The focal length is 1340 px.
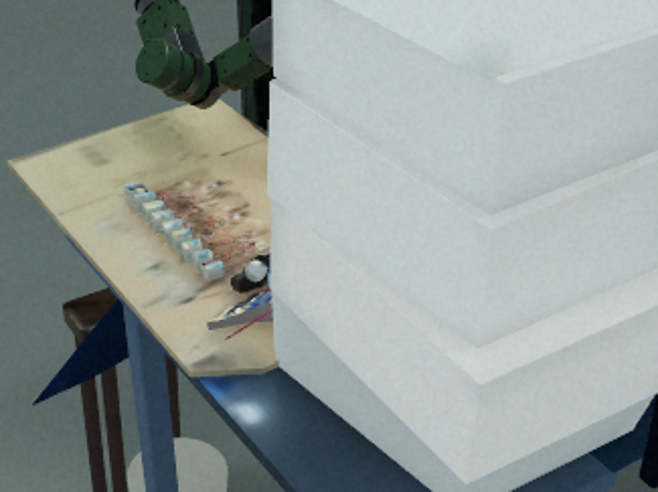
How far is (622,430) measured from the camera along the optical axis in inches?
58.56

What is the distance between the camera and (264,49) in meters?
1.802

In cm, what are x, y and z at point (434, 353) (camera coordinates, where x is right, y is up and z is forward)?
(9.8, -9.9, 124.6)

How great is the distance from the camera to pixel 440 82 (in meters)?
1.165

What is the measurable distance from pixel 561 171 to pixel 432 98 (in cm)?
13.2

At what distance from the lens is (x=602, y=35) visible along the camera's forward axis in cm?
114.6

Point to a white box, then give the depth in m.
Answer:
[448,241], 1.215 m

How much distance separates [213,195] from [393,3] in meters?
0.752

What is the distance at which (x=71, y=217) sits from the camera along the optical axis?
71.72 inches

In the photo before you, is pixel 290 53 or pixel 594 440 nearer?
pixel 290 53

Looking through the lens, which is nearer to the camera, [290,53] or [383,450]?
[290,53]

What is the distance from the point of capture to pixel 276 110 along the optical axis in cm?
136.9

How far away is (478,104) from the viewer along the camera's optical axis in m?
1.136

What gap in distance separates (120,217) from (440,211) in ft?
2.367

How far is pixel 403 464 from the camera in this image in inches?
57.31

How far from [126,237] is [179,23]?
316 millimetres

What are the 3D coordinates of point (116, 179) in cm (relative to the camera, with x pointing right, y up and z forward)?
(-30.1, 9.5, 189.7)

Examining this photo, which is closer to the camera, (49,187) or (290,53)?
(290,53)
